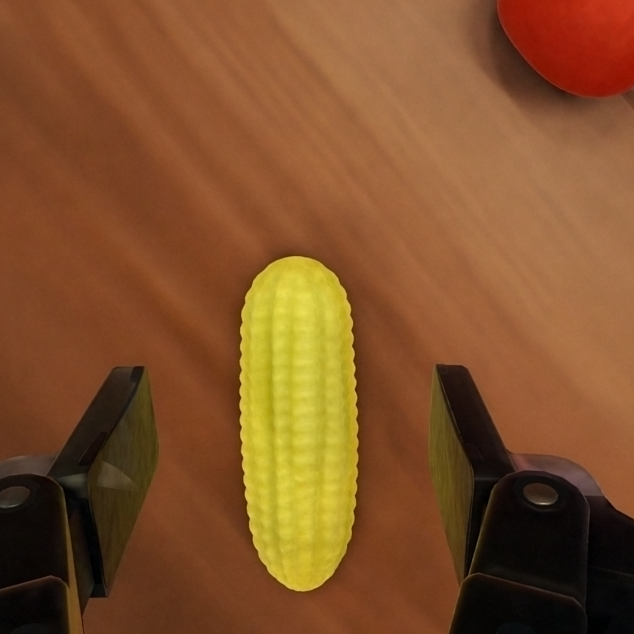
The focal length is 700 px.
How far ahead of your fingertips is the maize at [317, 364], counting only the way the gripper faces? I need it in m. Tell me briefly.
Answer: 0.042 metres forward.
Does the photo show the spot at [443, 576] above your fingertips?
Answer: No.
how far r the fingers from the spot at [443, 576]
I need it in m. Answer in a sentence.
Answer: The fingertips are 0.111 metres from the spot at [443, 576].
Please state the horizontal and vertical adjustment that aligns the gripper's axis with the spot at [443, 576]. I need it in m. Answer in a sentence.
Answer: To center the spot at [443, 576] on the tool axis, the gripper moves 0.043 metres right and 0.089 metres down.
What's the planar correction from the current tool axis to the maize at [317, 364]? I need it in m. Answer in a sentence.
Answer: The alignment correction needed for the maize at [317, 364] in the tool frame is 0.004 metres right and 0.013 metres down.
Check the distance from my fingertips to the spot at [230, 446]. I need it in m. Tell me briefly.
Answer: About 0.084 metres.
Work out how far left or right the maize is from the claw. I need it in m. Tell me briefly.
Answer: 0.004 metres right to line up with the maize.
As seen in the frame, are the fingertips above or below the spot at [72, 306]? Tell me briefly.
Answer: The fingertips appear below the spot at [72, 306] in the frame.
